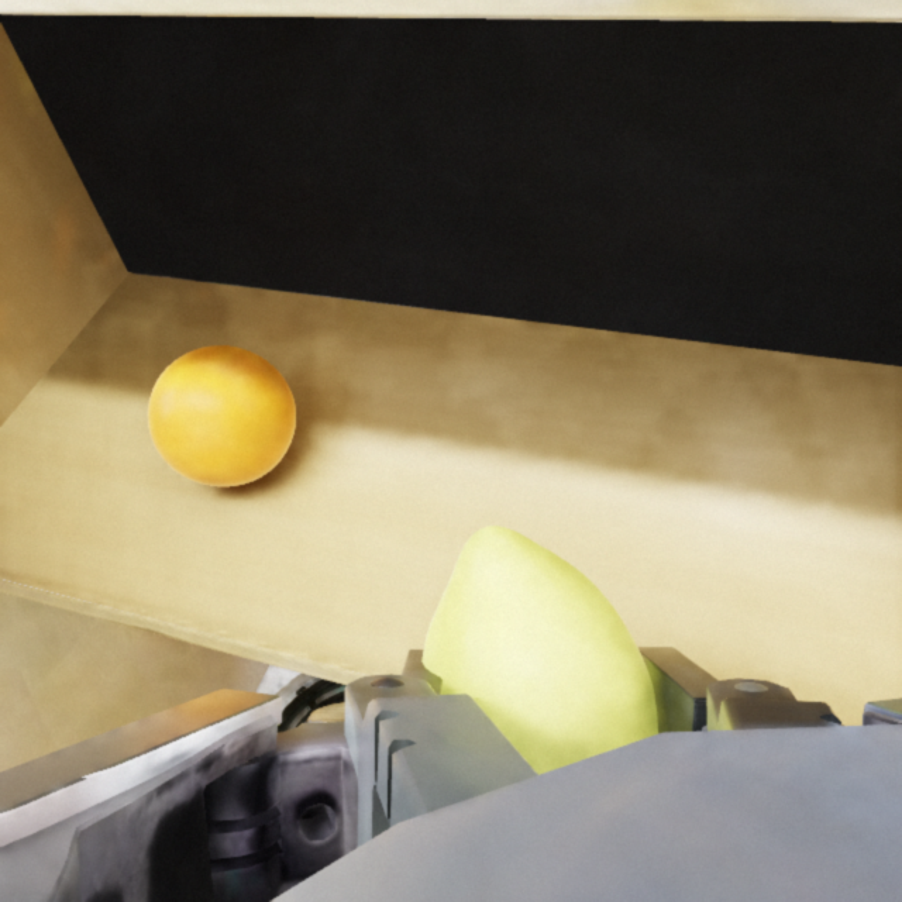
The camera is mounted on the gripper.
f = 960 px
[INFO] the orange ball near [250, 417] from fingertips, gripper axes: Left 7 centimetres, up 5 centimetres, forward 10 centimetres.
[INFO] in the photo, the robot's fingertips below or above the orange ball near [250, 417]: Below.
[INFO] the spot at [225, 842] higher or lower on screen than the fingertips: Lower.
